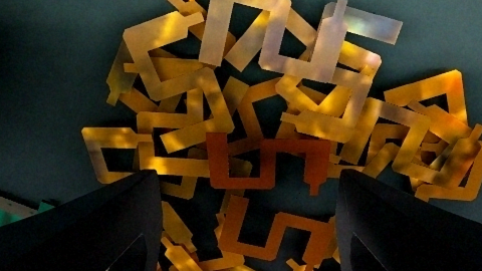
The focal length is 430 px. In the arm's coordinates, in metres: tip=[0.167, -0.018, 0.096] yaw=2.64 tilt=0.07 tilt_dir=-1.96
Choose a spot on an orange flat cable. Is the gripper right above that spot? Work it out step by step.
Orange flat cable: pixel (313, 161)
Spot straight below the gripper: (250, 168)
Offset right in the image ~ 0.016 m
Offset up in the image ~ 0.003 m
Image right, in the arm's axes = (cos(yaw), sin(yaw)) = (cos(2.64), sin(2.64)) = (-0.877, 0.481)
Image up, in the arm's axes = (-sin(yaw), cos(yaw)) = (-0.481, -0.877)
Move = offset right * image right + offset up * image up = 0.016 * (-0.877, 0.481) + 0.003 * (-0.481, -0.877) = (-0.015, 0.005) m
New position = tip + move = (0.167, -0.018) + (-0.015, 0.005) = (0.152, -0.013) m
Length of the move = sqrt((-0.015)**2 + 0.005**2) = 0.016 m
Lined up (within 0.02 m)? 0.016 < 0.02, so yes
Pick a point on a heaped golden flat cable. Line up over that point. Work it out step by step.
Heaped golden flat cable: pixel (165, 25)
Spot straight below the gripper: (250, 168)
Offset right in the image ~ -0.016 m
Offset up in the image ~ 0.033 m
Image right, in the arm's axes = (cos(yaw), sin(yaw)) = (cos(2.64), sin(2.64)) = (-0.877, 0.481)
Image up, in the arm's axes = (-sin(yaw), cos(yaw)) = (-0.481, -0.877)
Move = offset right * image right + offset up * image up = -0.016 * (-0.877, 0.481) + 0.033 * (-0.481, -0.877) = (-0.002, -0.037) m
New position = tip + move = (0.167, -0.018) + (-0.002, -0.037) = (0.165, -0.055) m
Length of the move = sqrt((-0.002)**2 + (-0.037)**2) = 0.037 m
Lined up before the move (within 0.02 m)? 0.037 >= 0.02, so no
